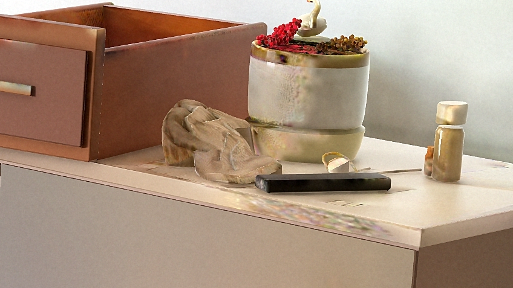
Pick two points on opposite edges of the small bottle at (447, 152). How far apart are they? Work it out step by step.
True span: about 3.3 cm
Edges: (433, 152), (462, 154)
Span in the image = sqrt((462 - 433)^2 + (154 - 152)^2) = 29 px
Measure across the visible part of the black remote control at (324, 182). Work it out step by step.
True span: about 15.6 cm
Edges: (254, 184), (391, 181)
Span in the image = sqrt((391 - 254)^2 + (184 - 181)^2) = 137 px
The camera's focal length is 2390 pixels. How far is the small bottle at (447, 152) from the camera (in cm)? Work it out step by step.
Distance from the camera = focal length * true span / span in the image = 2390 * 3.3 / 29 = 272.0 cm
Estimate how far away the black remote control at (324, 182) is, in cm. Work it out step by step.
Distance from the camera = focal length * true span / span in the image = 2390 * 15.6 / 137 = 272.1 cm
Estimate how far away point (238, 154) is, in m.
2.67
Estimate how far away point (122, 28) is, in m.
3.09
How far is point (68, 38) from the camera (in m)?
2.66
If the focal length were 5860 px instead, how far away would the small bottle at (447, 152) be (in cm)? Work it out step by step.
Distance from the camera = focal length * true span / span in the image = 5860 * 3.3 / 29 = 666.8 cm
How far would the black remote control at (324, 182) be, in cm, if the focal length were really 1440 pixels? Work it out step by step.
Distance from the camera = focal length * true span / span in the image = 1440 * 15.6 / 137 = 164.0 cm
